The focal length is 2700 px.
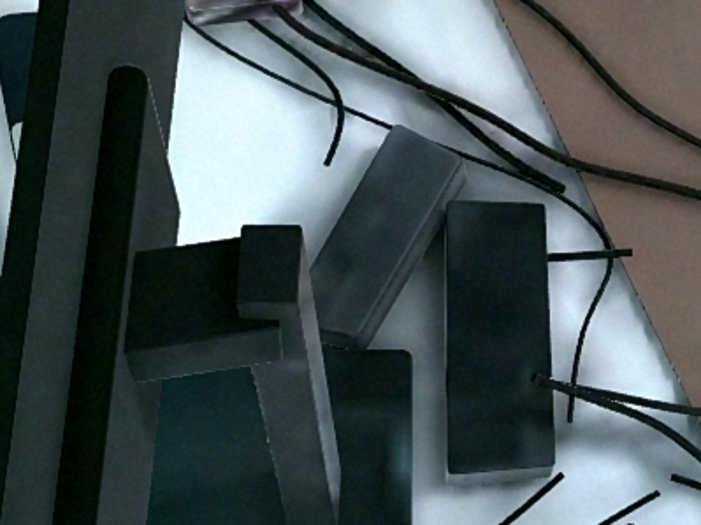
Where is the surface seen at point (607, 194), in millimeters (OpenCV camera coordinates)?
(144, -38, 1511)

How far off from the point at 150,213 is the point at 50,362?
150mm

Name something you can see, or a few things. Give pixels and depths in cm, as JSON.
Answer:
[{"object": "black box", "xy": [491, 445], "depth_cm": 144.1}, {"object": "screen", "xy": [199, 359], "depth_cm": 117.6}]

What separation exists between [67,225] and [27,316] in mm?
84

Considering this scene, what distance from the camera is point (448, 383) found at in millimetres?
1454

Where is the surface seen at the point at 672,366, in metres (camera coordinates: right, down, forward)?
(0.177, 0.057, 1.480)

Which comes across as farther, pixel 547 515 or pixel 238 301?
pixel 547 515

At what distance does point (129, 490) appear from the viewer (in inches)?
47.16

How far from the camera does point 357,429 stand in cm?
146.6

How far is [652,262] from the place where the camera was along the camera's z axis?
58.85 inches

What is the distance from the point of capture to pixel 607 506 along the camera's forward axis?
1454 mm

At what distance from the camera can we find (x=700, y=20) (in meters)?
1.547

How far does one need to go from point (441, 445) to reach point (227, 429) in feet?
0.383

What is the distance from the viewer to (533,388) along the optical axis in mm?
1451

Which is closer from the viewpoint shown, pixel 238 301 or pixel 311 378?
pixel 238 301

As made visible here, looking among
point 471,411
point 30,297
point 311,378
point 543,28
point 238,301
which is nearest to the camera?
point 30,297

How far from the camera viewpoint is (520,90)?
154.4 centimetres

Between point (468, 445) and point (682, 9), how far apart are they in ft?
0.970
